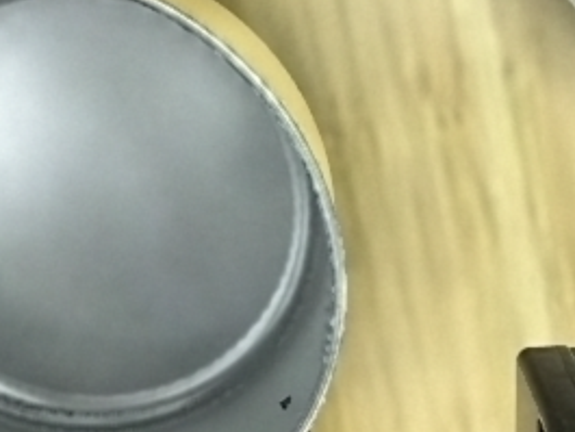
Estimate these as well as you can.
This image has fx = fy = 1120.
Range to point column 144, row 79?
25.3 centimeters
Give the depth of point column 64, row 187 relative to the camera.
26.0 centimeters
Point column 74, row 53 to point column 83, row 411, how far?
8.6 centimeters
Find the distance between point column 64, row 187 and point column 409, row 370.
9.2 centimeters
